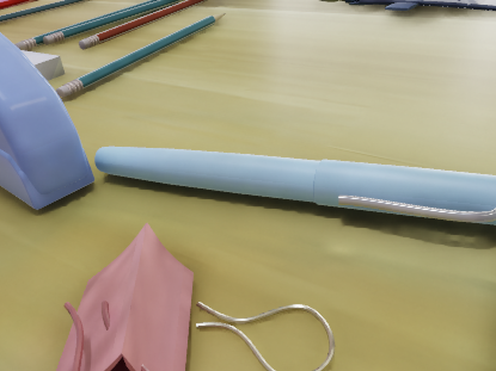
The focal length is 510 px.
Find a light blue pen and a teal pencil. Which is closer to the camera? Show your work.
Light blue pen: at (430, 191), depth ≈ 14.7 cm
Teal pencil: at (173, 39), depth ≈ 35.5 cm
Compare the depths: 14.7 < 35.5
Answer: light blue pen
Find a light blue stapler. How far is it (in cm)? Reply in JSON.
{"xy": [17, 96], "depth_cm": 17.1}
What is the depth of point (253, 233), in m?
0.16
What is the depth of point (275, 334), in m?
0.12
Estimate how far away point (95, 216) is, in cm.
17.6
